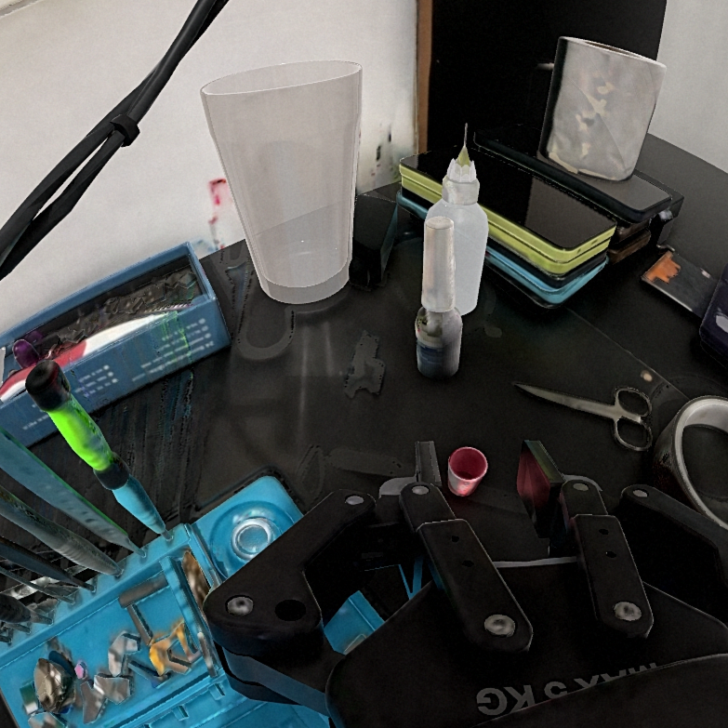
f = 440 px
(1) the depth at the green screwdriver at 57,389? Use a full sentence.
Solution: The green screwdriver at 57,389 lies at roughly 9.0 centimeters from the camera.
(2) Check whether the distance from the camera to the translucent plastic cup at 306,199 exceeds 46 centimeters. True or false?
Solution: false
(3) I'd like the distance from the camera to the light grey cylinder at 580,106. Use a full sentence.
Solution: The camera is separated from the light grey cylinder at 580,106 by 24.0 centimeters.
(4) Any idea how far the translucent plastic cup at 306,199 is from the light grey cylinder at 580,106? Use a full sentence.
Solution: The vector from the translucent plastic cup at 306,199 to the light grey cylinder at 580,106 has a length of 20.4 centimeters.
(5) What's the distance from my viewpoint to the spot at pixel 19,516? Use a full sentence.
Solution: In this image, the depth of the spot at pixel 19,516 is roughly 9.7 centimeters.
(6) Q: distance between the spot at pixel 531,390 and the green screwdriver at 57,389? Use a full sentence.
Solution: A string stretched from the spot at pixel 531,390 to the green screwdriver at 57,389 would measure 21.4 centimeters.
